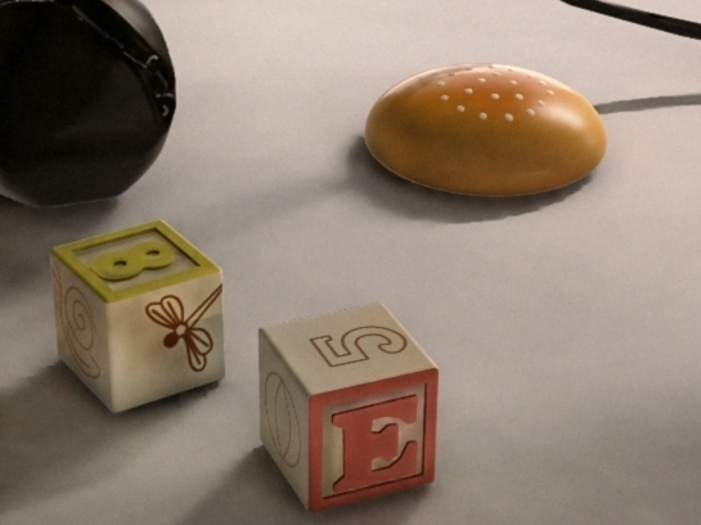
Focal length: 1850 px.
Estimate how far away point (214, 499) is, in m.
0.400
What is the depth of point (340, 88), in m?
0.593
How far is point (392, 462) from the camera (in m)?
0.400
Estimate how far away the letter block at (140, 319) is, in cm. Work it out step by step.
Physical size ≈ 4.1 cm
Edge pixels: (117, 230), (162, 397)
Size in the image = √((162 - 117)² + (397 - 230)²) = 173 px
Distance from the camera = focal length × physical size / size in the image = 1850 × 4.1 / 173 = 43.8 cm
